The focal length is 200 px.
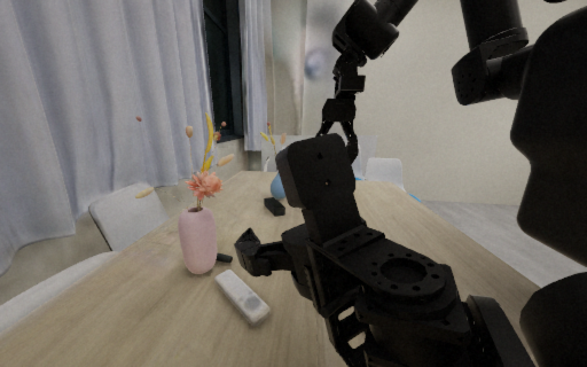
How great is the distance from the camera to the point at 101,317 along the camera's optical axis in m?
0.34

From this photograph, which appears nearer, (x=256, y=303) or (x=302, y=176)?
(x=302, y=176)

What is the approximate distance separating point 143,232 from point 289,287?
91.9 cm

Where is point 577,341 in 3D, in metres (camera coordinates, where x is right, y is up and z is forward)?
(0.114, -0.063, 0.079)

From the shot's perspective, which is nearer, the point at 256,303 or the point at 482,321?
the point at 482,321

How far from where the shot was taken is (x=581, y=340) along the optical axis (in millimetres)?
78

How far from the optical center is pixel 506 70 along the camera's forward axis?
0.39m

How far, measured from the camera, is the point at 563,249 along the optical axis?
12.05 inches

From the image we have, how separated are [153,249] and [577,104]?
0.84m

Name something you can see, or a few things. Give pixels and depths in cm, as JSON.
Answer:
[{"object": "white rectangular bar", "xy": [236, 290], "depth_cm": 38.7}, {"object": "pink vase", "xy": [203, 231], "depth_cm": 40.4}, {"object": "black rectangular block", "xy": [278, 208], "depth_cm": 72.2}]

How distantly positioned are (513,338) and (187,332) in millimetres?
400

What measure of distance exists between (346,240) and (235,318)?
0.32m

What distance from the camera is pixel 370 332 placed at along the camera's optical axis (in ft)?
0.34

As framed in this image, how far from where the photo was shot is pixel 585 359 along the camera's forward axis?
75 mm

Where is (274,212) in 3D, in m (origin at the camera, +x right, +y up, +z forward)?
(-0.069, -0.107, 0.723)

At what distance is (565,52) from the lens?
28.0 cm

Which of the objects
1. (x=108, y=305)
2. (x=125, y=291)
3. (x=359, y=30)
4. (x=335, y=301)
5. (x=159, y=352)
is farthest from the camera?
(x=359, y=30)

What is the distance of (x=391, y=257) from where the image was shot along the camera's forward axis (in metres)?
0.11
